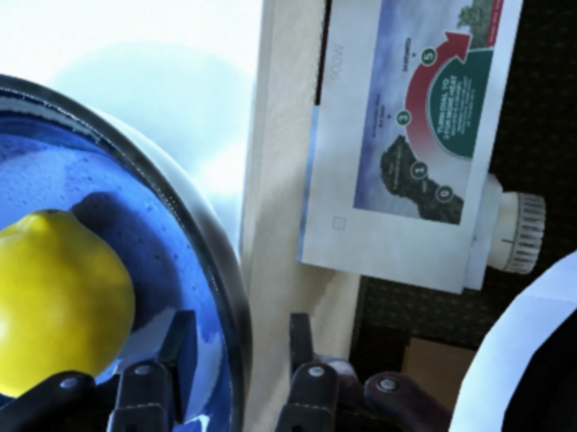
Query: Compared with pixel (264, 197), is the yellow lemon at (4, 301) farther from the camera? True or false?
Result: False.
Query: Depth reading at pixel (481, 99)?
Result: 13.1 in.
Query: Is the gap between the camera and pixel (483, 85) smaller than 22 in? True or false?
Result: True.
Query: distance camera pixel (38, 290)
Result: 7.1 in.
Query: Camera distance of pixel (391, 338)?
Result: 40.2 in.
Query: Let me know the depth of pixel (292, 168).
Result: 13.5 in.
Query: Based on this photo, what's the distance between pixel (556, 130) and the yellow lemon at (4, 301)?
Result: 35.1 in.
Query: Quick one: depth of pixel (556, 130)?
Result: 33.8 in.
